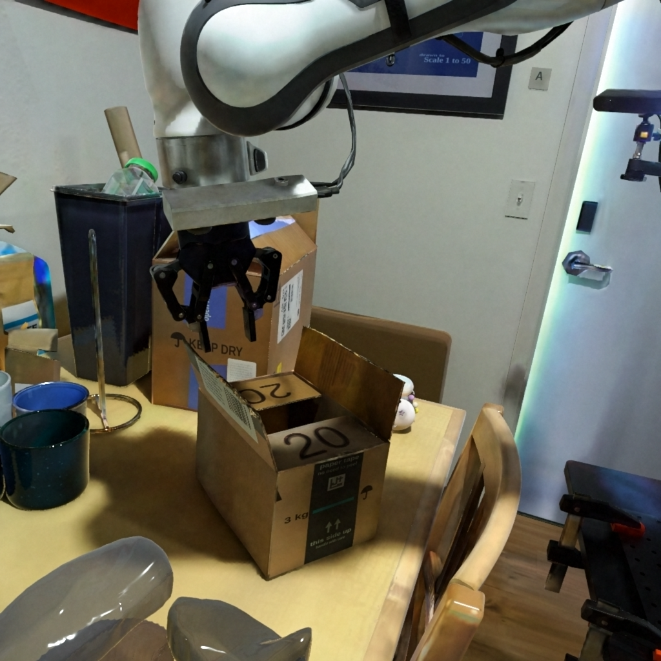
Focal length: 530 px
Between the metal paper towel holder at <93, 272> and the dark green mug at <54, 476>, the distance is 30.7cm.
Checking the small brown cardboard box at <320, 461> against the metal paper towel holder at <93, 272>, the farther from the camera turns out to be the metal paper towel holder.
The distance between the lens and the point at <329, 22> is 36.5cm.
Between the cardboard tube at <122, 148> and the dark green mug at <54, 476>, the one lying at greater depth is the cardboard tube.
